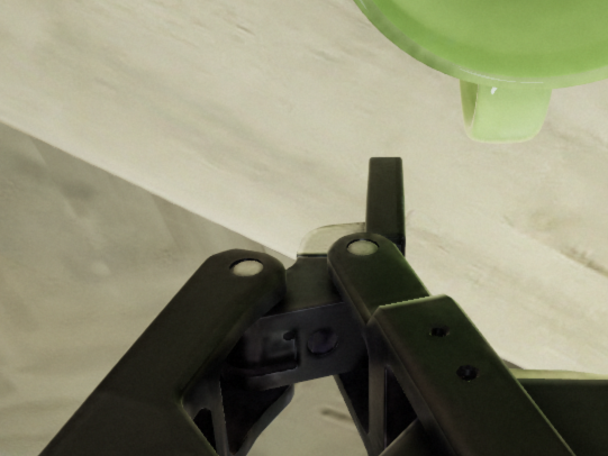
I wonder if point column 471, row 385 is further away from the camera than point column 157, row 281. no
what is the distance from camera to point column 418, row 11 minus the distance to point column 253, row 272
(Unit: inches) Depth difference is 1.4 inches.
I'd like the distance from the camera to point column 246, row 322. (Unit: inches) Depth: 4.4 inches.
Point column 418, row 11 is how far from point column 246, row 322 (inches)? I get 3.1 inches.
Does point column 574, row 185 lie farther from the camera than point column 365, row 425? yes
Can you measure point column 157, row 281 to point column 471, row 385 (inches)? approx 52.2 inches
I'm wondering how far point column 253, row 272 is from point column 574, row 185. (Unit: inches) Roughly 8.1 inches.
